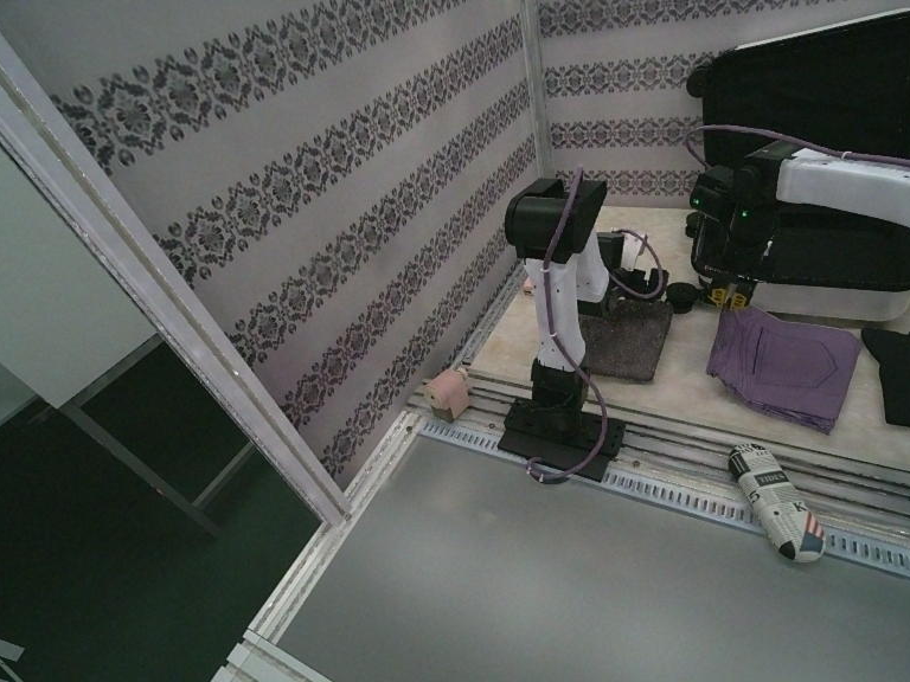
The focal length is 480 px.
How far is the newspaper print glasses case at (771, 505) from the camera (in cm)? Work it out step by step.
True size ≈ 6.4 cm
Edge pixels: (756, 516), (796, 489)
Size in pixels = sqrt((796 - 756)^2 + (516 - 489)^2) = 48 px
Depth = focal length * true size / size in pixels = 480 * 6.4 / 48 = 64.0 cm
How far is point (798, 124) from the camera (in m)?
0.98
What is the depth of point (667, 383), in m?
0.86
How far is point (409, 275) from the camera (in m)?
0.90
